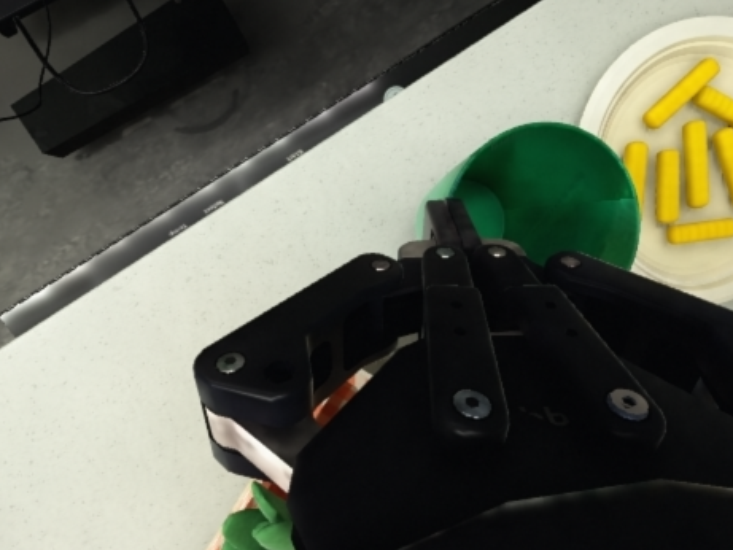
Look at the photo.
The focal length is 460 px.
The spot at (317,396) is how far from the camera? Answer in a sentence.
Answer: In this image, the depth of the spot at (317,396) is roughly 11.0 centimetres.
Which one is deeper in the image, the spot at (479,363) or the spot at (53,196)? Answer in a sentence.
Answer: In terms of distance to the camera, between the spot at (53,196) and the spot at (479,363) the larger belongs to the spot at (53,196).
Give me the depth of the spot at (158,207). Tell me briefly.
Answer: The spot at (158,207) is at a depth of 107.9 centimetres.
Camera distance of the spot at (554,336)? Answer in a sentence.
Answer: In this image, the depth of the spot at (554,336) is roughly 8.9 centimetres.
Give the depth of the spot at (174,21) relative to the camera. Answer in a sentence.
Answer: Looking through the camera, the spot at (174,21) is about 90.8 centimetres away.
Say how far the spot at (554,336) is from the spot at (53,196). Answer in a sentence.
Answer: The 3D distance between the spot at (554,336) and the spot at (53,196) comes to 123.7 centimetres.
